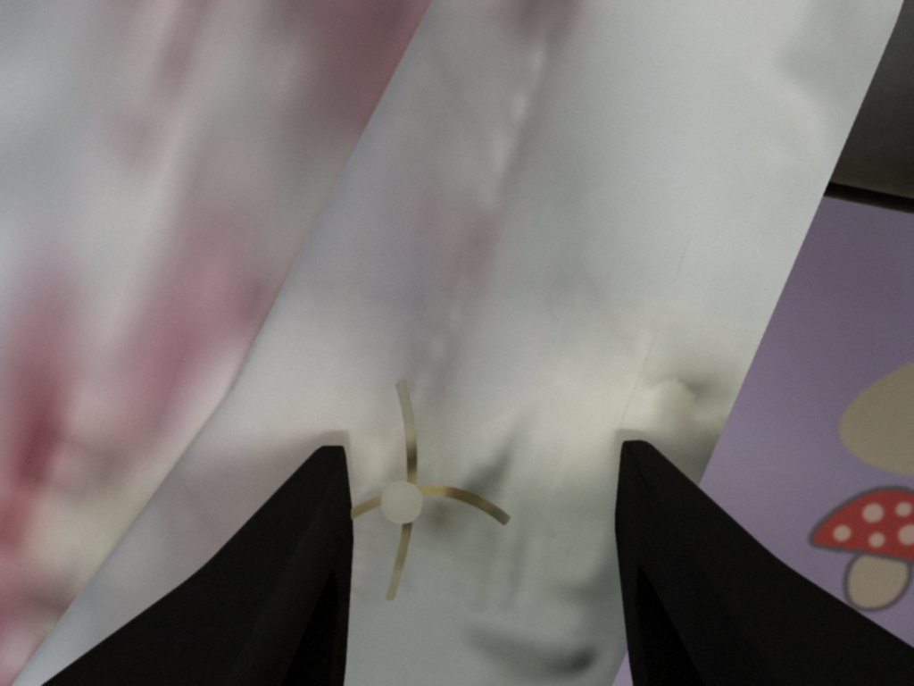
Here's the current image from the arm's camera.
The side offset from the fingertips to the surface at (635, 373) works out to 2 centimetres right.
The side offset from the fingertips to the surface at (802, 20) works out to 3 centimetres right.
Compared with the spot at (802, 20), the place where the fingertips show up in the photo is lower.
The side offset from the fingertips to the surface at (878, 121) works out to 14 centimetres right.
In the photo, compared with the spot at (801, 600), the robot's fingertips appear higher.
